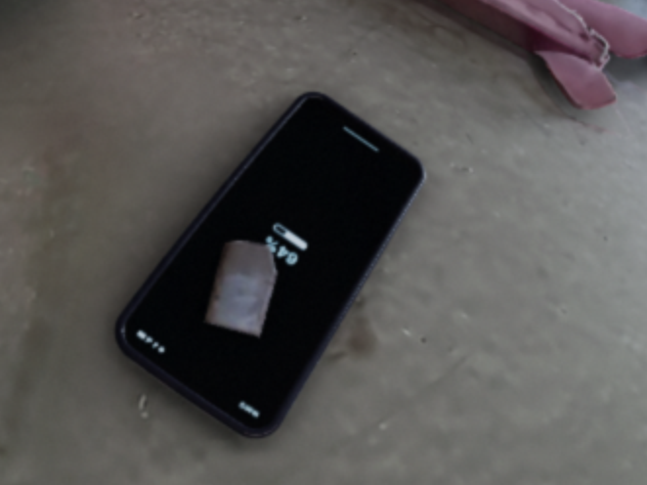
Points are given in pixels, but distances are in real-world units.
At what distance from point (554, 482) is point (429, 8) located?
1.037ft

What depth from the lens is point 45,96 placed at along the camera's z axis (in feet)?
0.90

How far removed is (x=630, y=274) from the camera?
328 mm

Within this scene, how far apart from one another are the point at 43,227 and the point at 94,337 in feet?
0.19

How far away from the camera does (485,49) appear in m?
0.37

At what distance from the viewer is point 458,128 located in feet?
1.10

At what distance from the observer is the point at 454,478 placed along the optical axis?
0.25 metres

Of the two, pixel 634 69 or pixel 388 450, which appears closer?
pixel 388 450

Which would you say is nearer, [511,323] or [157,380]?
[157,380]

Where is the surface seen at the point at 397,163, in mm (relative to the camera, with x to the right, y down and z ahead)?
(40, -42, 300)

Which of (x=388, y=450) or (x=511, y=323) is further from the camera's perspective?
(x=511, y=323)

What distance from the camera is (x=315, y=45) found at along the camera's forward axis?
1.084ft

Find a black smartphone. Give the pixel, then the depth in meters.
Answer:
[301,173], 0.283 meters

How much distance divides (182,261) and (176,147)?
0.215 ft

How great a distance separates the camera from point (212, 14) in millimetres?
319

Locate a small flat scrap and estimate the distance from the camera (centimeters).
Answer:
[239, 282], 24.6 centimeters

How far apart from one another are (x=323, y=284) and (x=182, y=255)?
0.217 ft

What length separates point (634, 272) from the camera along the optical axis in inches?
12.98

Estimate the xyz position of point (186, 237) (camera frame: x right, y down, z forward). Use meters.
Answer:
(-0.063, -0.002, 0.255)
